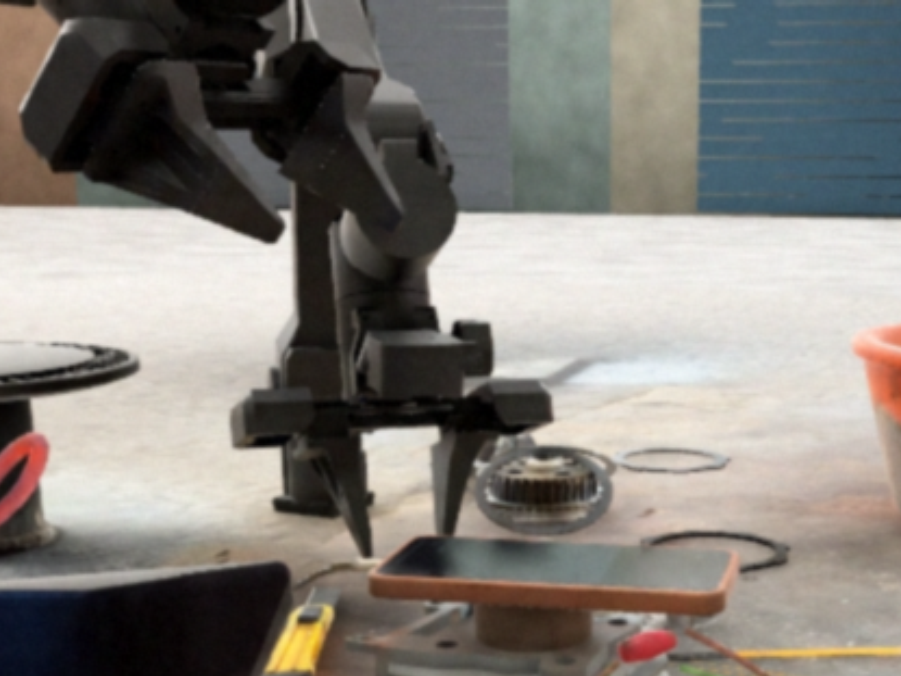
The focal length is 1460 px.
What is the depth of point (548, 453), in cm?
126.0
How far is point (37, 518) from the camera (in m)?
1.139
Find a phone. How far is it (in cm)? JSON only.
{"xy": [665, 581], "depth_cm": 67.3}
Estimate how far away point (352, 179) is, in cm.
68.3
